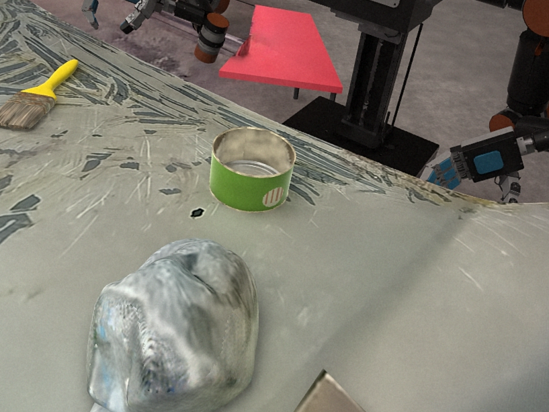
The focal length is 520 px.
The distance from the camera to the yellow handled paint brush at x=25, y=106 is 27.6 inches.
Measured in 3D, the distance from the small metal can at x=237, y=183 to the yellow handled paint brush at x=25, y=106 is 12.8 inches.
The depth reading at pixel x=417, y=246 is 24.3 inches.
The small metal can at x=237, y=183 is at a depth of 23.3 inches.
